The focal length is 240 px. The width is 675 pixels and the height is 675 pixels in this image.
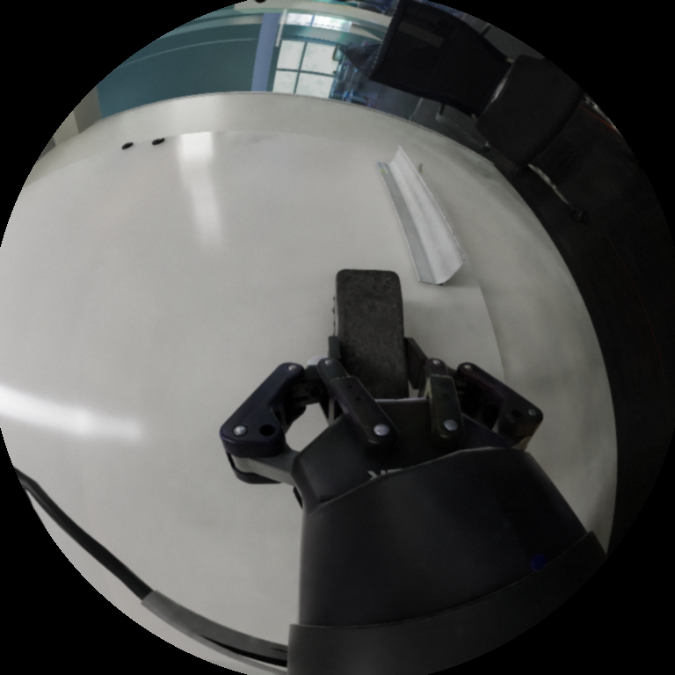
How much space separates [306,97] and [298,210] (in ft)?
3.44

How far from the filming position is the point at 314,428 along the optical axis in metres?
0.18

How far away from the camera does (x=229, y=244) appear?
22.4 centimetres

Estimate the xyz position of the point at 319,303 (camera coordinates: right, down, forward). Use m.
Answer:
(-0.017, -0.031, 0.220)

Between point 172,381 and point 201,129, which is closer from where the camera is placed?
point 172,381

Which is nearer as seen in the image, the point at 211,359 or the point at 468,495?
the point at 468,495

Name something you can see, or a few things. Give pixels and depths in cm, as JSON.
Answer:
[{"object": "whiteboard marker tray", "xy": [428, 255], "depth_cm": 28.5}, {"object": "mesh back chair", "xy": [506, 129], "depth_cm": 48.7}]

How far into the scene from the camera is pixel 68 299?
14.8 centimetres

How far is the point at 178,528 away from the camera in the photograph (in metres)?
0.11

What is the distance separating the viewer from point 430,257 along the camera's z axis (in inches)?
11.14

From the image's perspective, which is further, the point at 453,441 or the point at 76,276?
the point at 76,276

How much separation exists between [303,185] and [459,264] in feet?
0.77

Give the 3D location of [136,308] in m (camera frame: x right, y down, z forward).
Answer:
(-0.191, -0.028, 0.172)

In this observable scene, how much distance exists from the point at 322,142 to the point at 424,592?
22.17 inches

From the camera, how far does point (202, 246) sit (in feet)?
0.71

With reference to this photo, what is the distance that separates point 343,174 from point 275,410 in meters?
0.38

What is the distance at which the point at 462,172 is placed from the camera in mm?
634

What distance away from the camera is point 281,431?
0.252ft
